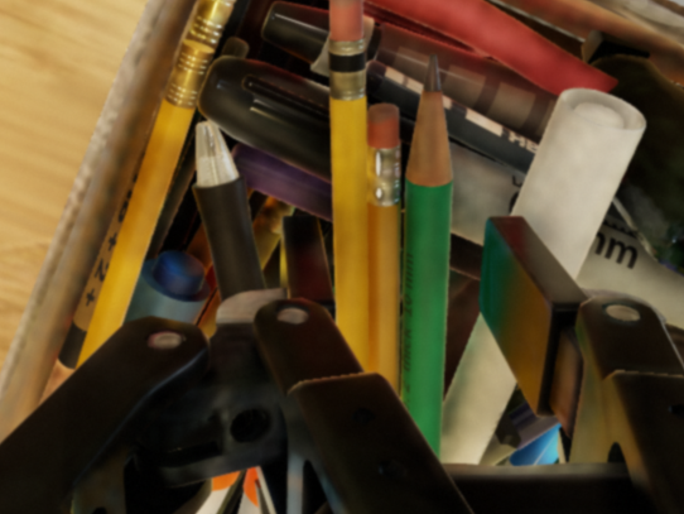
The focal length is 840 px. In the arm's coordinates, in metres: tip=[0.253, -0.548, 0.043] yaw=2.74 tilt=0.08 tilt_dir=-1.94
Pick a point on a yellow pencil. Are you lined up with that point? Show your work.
Yellow pencil: at (385, 347)
Spot straight below the gripper: (391, 241)
Gap right in the picture: about 0.001 m
Gap up in the picture: about -0.027 m
Picture right, in the arm's axes = (cos(yaw), sin(yaw)) = (cos(2.74), sin(2.74)) = (-0.920, 0.391)
Picture up, in the arm's axes = (-sin(yaw), cos(yaw)) = (-0.391, -0.920)
Move = gap right * picture right + gap up * picture up = 0.001 * (-0.920, 0.391) + (-0.027) * (-0.391, -0.920) = (0.010, 0.025) m
Target = tip + move = (0.253, -0.548) + (0.010, 0.025) = (0.263, -0.523) m
Distance to move = sqrt(0.010^2 + 0.025^2) = 0.027 m
Lined up (within 0.02 m)? 0.027 >= 0.02, so no
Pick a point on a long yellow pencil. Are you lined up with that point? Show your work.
Long yellow pencil: at (345, 118)
Spot straight below the gripper: (391, 241)
Gap right in the picture: about -0.011 m
Gap up in the picture: about 0.028 m
Picture right, in the arm's axes = (cos(yaw), sin(yaw)) = (cos(2.74), sin(2.74)) = (-0.920, 0.391)
Picture up, in the arm's axes = (-sin(yaw), cos(yaw)) = (-0.391, -0.920)
Move = gap right * picture right + gap up * picture up = -0.011 * (-0.920, 0.391) + 0.028 * (-0.391, -0.920) = (-0.001, -0.030) m
Target = tip + move = (0.253, -0.548) + (-0.001, -0.030) = (0.252, -0.578) m
Distance to move = sqrt((-0.001)^2 + (-0.030)^2) = 0.030 m
Lined up (within 0.02 m)? 0.030 >= 0.02, so no
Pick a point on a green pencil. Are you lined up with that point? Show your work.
Green pencil: at (433, 231)
Spot straight below the gripper: (391, 241)
Gap right in the picture: about 0.008 m
Gap up in the picture: about 0.004 m
Picture right, in the arm's axes = (cos(yaw), sin(yaw)) = (cos(2.74), sin(2.74)) = (-0.920, 0.391)
Picture up, in the arm's axes = (-sin(yaw), cos(yaw)) = (-0.391, -0.920)
Move = gap right * picture right + gap up * picture up = 0.008 * (-0.920, 0.391) + 0.004 * (-0.391, -0.920) = (-0.009, -0.001) m
Target = tip + move = (0.253, -0.548) + (-0.009, -0.001) = (0.244, -0.549) m
Distance to move = sqrt((-0.009)^2 + (-0.001)^2) = 0.009 m
Lined up (within 0.02 m)? 0.009 < 0.02, so yes
